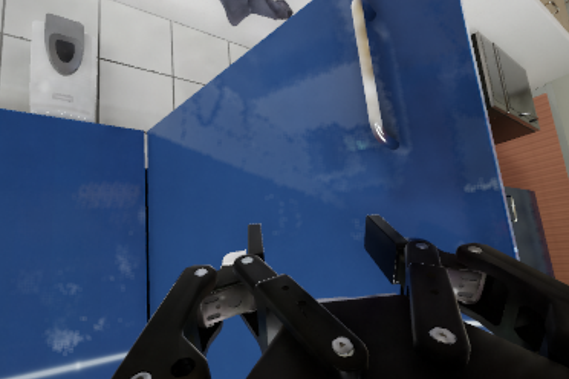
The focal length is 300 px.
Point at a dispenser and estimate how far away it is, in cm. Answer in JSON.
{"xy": [60, 40], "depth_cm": 67.7}
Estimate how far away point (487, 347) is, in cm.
7.7
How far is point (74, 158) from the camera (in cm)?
42.2
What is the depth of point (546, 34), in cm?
118.1
